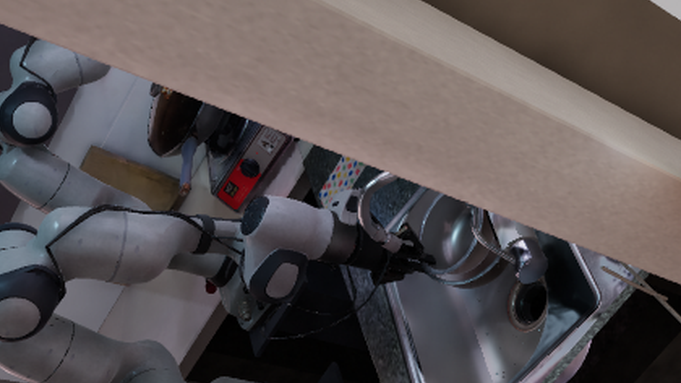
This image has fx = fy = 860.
- Judging by depth only, is the metal tap @ (531, 265) nearer to the viewer than the spot at (231, 343)?
- Yes
- Let me know whether the spot at (94, 375) is farther from the camera than 0.6 m.
- Yes
- Depth estimate for the spot at (258, 273), please. (Unit: m) Reply in plain English.
- Approximately 1.44 m.
- What's the depth of the spot at (138, 278) in this frame (m)? Reply in plain English.
- Around 1.37 m.
- Say the depth of the spot at (41, 361). (Unit: m) Reply in plain English.
- Its depth is about 1.38 m.
